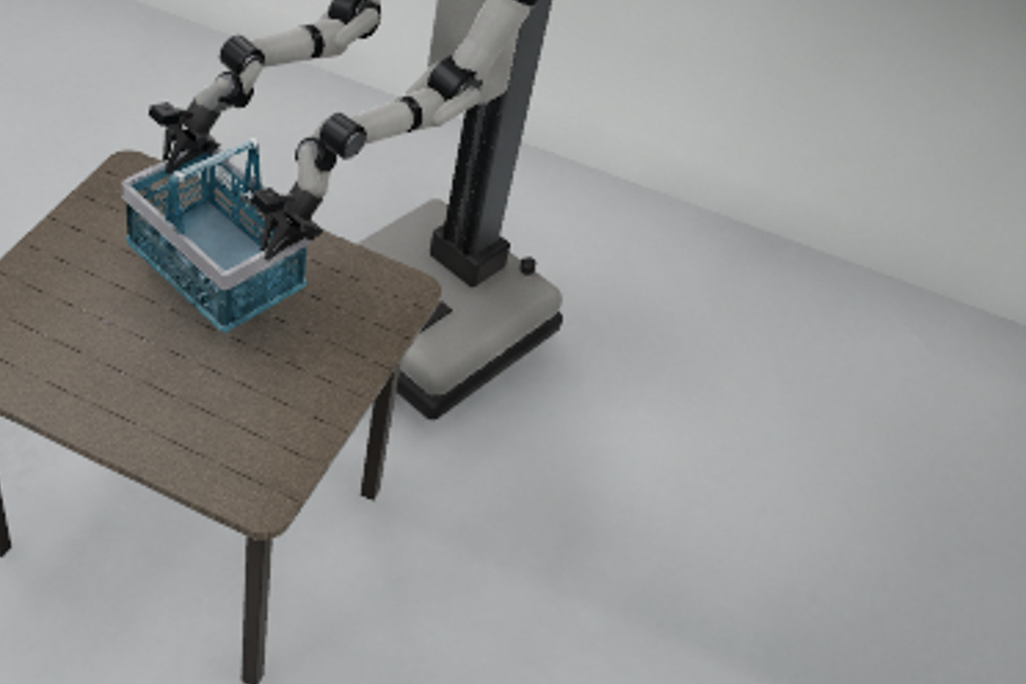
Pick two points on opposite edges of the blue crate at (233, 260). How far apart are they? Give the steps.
True size ≈ 30.8 cm
Edges: (179, 168), (258, 314)
Apparent size = √((258 − 179)² + (314 − 168)²) = 166 px
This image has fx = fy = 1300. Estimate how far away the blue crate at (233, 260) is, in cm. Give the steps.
Depth = focal length × true size / apparent size = 1300 × 30.8 / 166 = 241.2 cm
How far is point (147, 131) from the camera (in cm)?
377.4
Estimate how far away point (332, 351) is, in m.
2.404
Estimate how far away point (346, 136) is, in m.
2.194
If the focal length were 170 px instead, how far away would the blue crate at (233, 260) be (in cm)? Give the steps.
Depth = focal length × true size / apparent size = 170 × 30.8 / 166 = 31.5 cm
